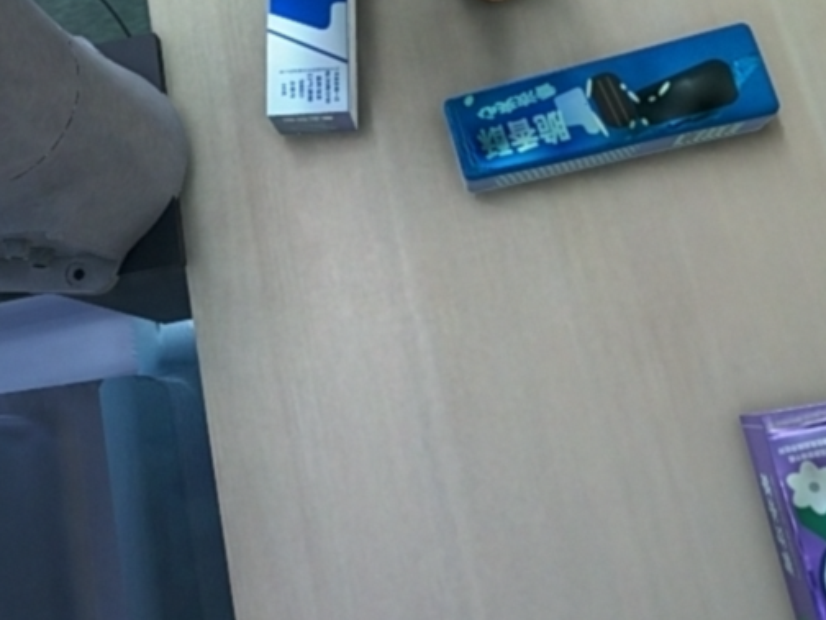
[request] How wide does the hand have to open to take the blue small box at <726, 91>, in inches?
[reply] 2.7 in
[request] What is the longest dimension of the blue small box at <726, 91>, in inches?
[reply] 7.8 in
